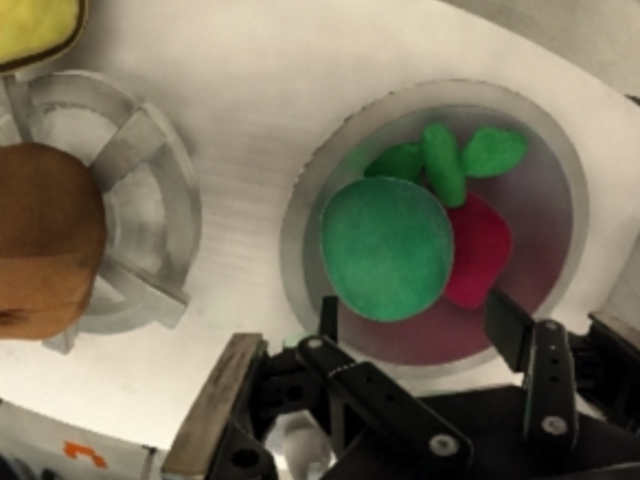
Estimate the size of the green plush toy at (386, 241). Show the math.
Actual size ≈ 6.3 cm
Endpoints: (386, 177), (386, 321)
Apparent size = 321 − 177 = 144 px
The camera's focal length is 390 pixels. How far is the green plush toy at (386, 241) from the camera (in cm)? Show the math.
Depth = focal length × actual size / apparent size = 390 × 6.3 / 144 = 17.1 cm
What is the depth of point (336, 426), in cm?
10.0
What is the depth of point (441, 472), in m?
0.063
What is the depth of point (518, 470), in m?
0.066
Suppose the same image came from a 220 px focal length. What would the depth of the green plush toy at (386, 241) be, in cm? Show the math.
Depth = focal length × actual size / apparent size = 220 × 6.3 / 144 = 9.6 cm
